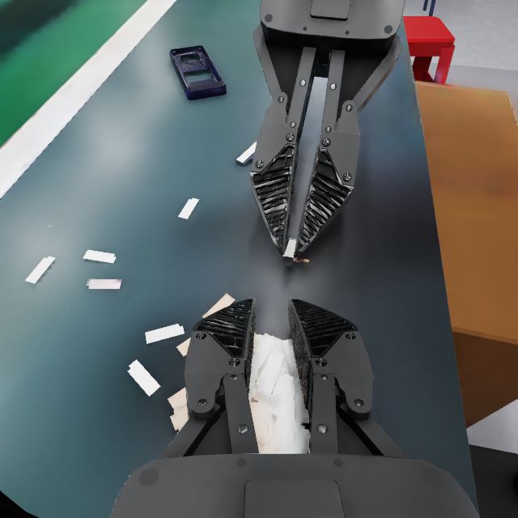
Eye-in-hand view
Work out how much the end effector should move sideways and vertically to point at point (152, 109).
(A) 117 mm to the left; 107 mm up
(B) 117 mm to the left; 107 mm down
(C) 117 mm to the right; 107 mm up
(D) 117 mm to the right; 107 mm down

A

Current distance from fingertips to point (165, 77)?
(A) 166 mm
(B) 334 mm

B

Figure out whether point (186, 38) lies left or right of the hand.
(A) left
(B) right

A

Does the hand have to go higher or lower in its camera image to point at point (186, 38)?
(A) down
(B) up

B

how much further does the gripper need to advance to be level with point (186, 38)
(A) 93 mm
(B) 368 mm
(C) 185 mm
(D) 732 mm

B

